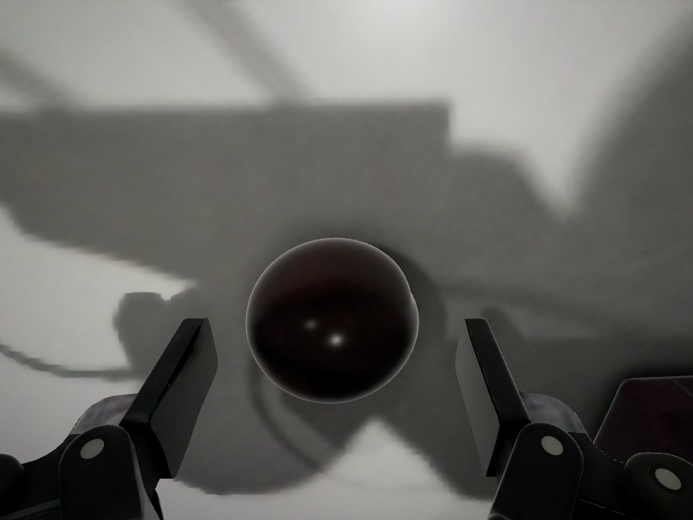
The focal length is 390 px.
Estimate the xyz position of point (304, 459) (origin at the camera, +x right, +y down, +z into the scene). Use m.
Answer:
(-0.022, 0.107, 0.210)

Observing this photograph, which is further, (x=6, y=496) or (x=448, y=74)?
(x=448, y=74)

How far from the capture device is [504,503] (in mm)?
66

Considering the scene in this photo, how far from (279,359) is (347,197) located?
58 millimetres

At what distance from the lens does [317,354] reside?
0.101 m

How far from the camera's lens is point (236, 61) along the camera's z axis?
112mm

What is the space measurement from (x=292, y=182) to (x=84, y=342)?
0.117 metres

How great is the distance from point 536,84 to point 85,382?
0.216 metres

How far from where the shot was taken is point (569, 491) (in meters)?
0.068

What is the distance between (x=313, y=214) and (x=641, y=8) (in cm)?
11.1

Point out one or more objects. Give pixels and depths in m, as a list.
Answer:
- dark red toy plum (363, 302): 0.103 m

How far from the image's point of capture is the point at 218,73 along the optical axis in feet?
0.375

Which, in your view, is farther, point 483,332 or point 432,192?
point 432,192

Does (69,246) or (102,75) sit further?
(69,246)

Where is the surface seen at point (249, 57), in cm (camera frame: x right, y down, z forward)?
(-2.7, -5.8, 11.2)

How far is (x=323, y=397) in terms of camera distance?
0.361 feet

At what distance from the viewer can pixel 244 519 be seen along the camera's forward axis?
9.55 inches

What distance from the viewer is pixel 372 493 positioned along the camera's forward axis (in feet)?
0.744
